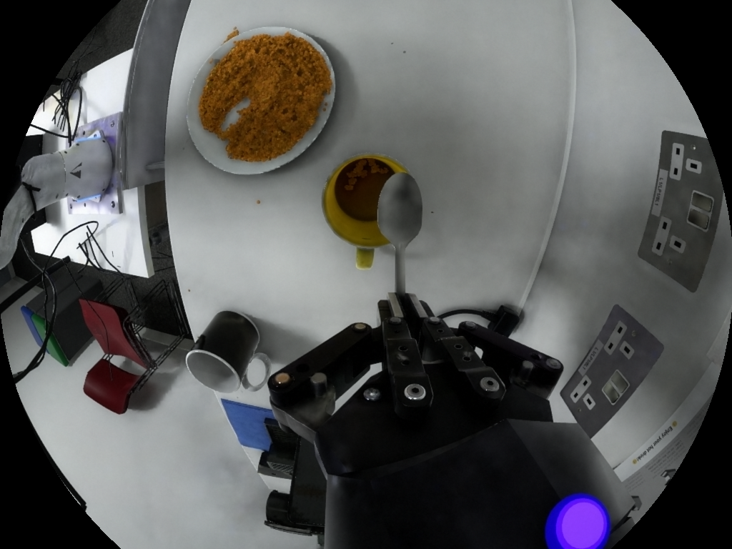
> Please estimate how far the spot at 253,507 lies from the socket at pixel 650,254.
Approx. 1421 millimeters.
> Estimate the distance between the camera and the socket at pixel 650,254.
Approx. 140 millimeters.
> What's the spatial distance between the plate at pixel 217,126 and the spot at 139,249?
Approx. 452 millimeters.
